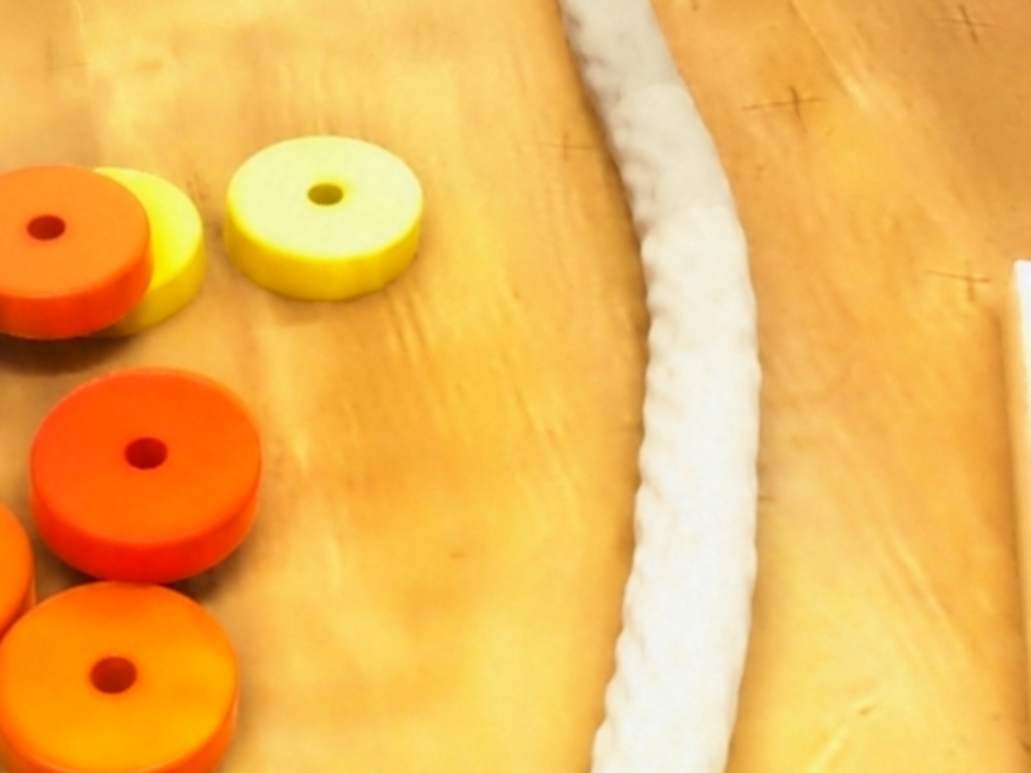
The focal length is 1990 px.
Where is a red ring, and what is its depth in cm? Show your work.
Position in the image: (128, 469)
Endpoints: (30, 478), (260, 478)
Apparent size = 260 - 30 = 230 px
Physical size ~ 3.5 cm
Depth = focal length * physical size / apparent size = 1990 * 3.5 / 230 = 30.3 cm
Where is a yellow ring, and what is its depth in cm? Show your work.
Position in the image: (334, 216)
Endpoints: (224, 219), (420, 219)
Apparent size = 420 - 224 = 196 px
Physical size ~ 3.6 cm
Depth = focal length * physical size / apparent size = 1990 * 3.6 / 196 = 36.6 cm
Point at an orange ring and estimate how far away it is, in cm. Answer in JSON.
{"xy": [139, 662], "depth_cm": 29.3}
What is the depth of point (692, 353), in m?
0.333
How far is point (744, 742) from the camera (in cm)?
29.5
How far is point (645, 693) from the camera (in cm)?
28.3
